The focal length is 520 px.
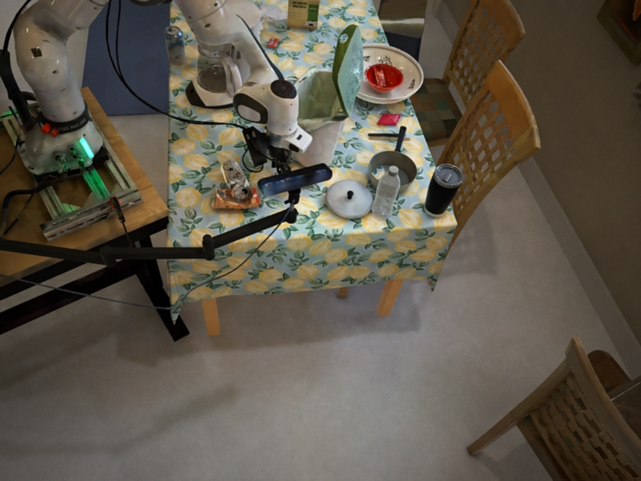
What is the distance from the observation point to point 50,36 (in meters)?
1.243

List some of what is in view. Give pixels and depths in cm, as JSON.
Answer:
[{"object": "small saucepan lid", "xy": [337, 200], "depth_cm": 164.8}, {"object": "crushed orange can", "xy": [220, 200], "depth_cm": 157.1}, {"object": "chair", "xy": [439, 114], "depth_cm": 245.2}]

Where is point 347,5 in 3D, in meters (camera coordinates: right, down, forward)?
(0.122, -1.051, 2.342)

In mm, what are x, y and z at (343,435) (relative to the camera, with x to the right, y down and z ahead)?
(87, 743, 1995)

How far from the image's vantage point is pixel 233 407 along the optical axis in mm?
2017

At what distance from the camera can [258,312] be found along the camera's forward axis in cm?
226.2

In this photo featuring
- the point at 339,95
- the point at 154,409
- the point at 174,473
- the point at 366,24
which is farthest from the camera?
the point at 366,24

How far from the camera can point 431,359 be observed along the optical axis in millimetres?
2211

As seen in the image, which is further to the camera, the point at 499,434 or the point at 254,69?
the point at 499,434

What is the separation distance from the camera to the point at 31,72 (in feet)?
3.936

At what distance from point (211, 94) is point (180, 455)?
4.254ft

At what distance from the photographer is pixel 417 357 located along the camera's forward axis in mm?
2211

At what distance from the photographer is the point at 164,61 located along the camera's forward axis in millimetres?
3150

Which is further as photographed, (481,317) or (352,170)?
(481,317)

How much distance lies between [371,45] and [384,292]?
0.989 metres

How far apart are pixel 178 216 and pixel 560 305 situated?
5.897 ft

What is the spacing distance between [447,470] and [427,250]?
85.6 cm

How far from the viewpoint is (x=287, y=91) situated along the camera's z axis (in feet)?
4.470
